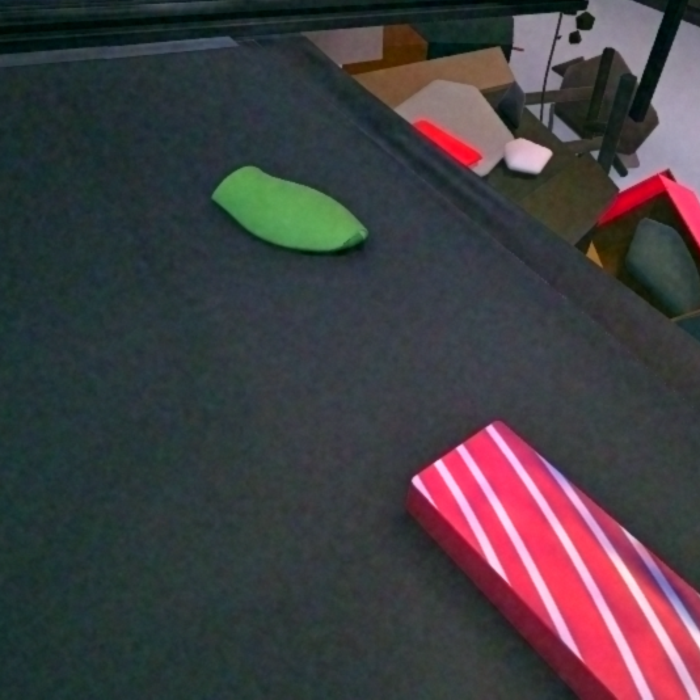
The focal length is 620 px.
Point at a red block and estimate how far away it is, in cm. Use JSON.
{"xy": [593, 578], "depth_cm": 11.8}
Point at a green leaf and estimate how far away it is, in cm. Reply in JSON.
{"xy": [296, 214], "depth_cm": 20.5}
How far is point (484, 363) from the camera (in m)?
0.174
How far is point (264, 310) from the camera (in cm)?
18.2
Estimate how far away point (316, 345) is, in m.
0.173
